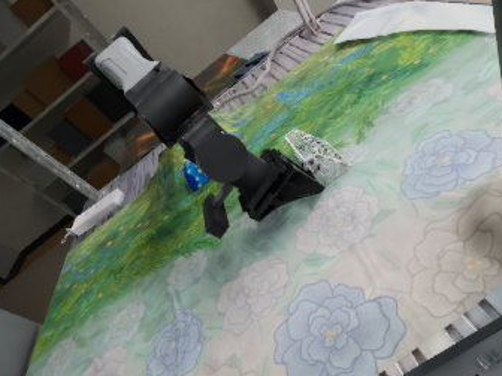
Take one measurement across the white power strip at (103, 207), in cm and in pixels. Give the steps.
True size ≈ 19.9 cm
Opposite edges: (71, 231), (123, 194)
Apparent size = √((123 - 71)² + (231 - 194)²) = 64 px
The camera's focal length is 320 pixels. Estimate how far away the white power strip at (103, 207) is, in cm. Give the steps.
Distance = focal length · true size / apparent size = 320 · 19.9 / 64 = 99.5 cm
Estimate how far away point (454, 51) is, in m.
0.573
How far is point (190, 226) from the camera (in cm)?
69.1
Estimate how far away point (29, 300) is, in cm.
108.2
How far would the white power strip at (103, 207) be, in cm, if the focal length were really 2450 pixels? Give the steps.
Distance = focal length · true size / apparent size = 2450 · 19.9 / 64 = 761.8 cm
